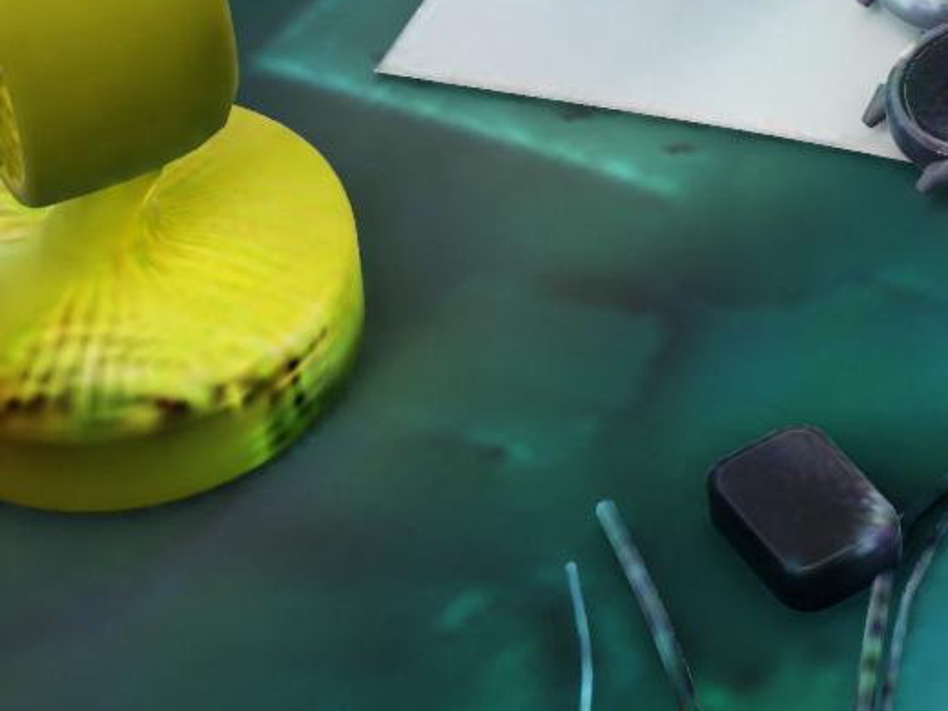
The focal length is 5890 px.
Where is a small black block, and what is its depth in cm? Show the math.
Location: (772, 496)
Edge pixels: (749, 565), (858, 469)
Size in the image = sqrt((858 - 749)^2 + (565 - 469)^2) = 145 px
True size: about 2.7 cm
Depth = focal length * true size / size in the image = 5890 * 2.7 / 145 = 109.7 cm
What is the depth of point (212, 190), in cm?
114.3
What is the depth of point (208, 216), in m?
1.137
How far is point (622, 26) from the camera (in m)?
1.212
